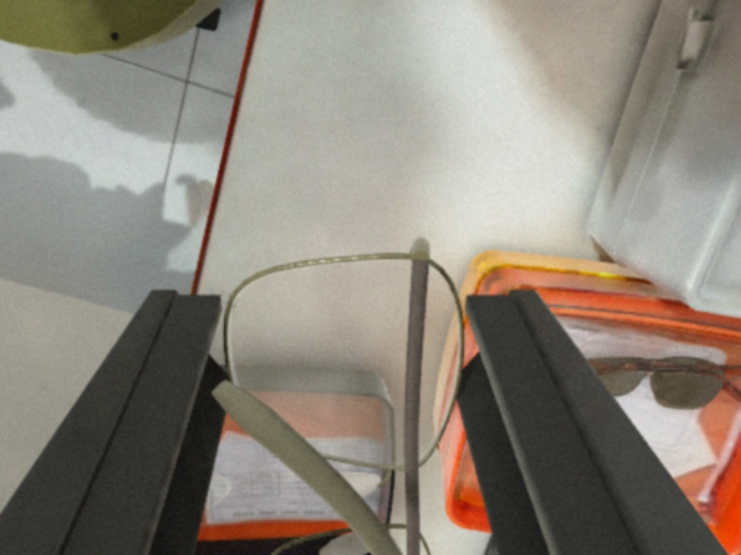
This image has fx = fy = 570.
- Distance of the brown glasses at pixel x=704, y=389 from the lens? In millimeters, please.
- 392 mm
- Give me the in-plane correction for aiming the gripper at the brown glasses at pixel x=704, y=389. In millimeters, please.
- 254 mm to the right, then 210 mm down
